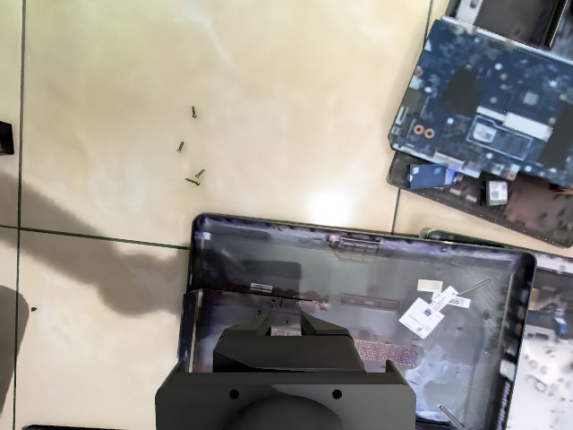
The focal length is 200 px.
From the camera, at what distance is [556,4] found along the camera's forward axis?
0.635 feet

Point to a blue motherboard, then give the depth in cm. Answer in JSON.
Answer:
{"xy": [481, 126], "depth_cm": 20.3}

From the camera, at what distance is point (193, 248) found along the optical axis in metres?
0.21

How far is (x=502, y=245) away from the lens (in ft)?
0.72

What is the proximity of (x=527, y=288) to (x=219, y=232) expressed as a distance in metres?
0.31

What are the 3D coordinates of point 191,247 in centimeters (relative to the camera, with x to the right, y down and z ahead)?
(-9.6, 3.3, 20.7)

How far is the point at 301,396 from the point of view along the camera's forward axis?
0.262 ft

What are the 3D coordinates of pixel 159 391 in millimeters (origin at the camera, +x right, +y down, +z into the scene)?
(-49, 69, 80)

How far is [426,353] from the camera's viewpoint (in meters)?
0.22

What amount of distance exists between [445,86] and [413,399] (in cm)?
25.7

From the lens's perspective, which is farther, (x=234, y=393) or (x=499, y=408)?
(x=499, y=408)

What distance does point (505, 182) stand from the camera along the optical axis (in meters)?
0.21

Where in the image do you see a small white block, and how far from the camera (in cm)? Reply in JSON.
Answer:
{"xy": [493, 196], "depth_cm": 21.3}

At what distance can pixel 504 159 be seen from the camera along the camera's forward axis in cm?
20.3

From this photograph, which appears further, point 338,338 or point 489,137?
point 489,137

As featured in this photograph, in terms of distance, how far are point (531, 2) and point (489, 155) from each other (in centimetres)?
15.9

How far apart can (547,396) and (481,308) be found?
0.467 ft

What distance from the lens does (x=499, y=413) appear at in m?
0.21

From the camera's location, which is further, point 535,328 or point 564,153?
point 535,328
